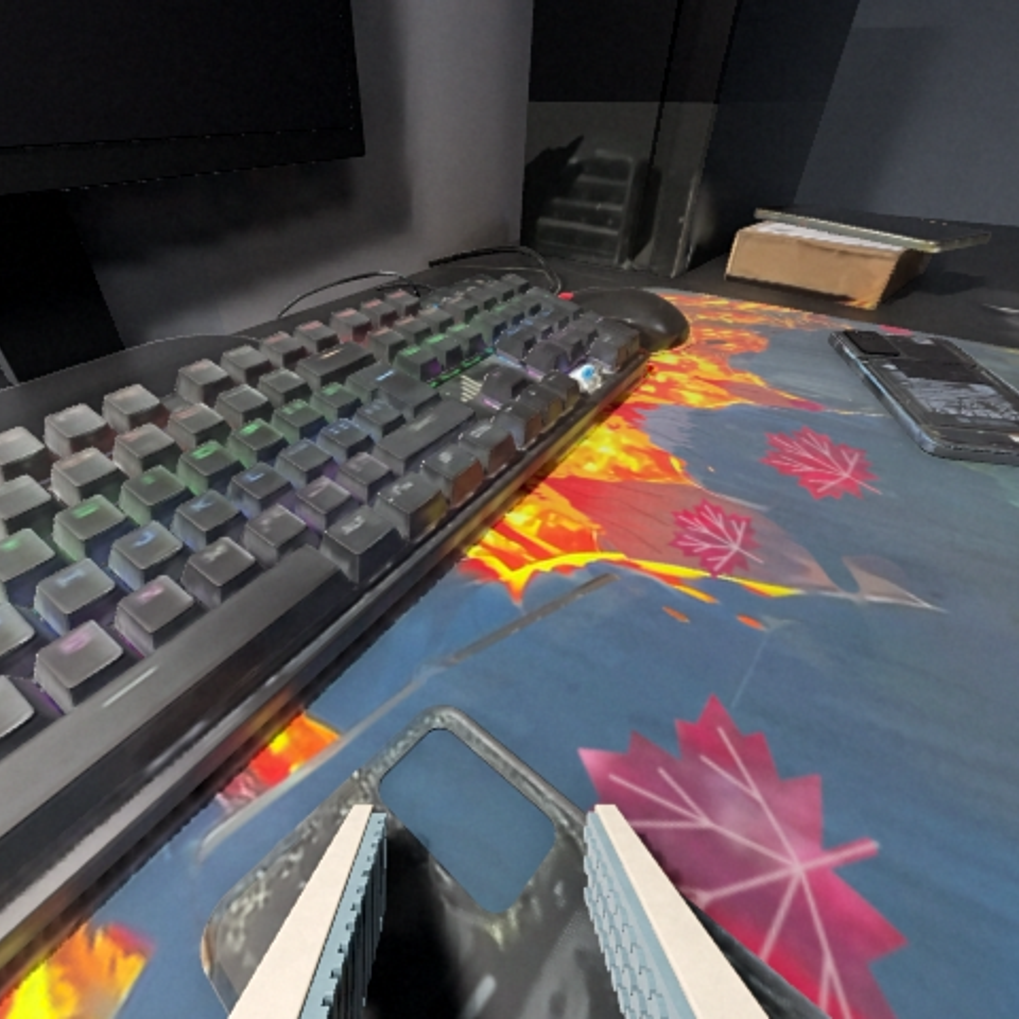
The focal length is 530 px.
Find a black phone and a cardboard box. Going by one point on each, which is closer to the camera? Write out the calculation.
Black phone: at (998, 425), depth ≈ 26.2 cm
Cardboard box: at (841, 257), depth ≈ 42.8 cm
Comparison: 26.2 < 42.8
Closer to the camera: black phone
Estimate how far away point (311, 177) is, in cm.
41.0
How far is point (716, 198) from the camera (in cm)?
49.4
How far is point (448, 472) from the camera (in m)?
0.192
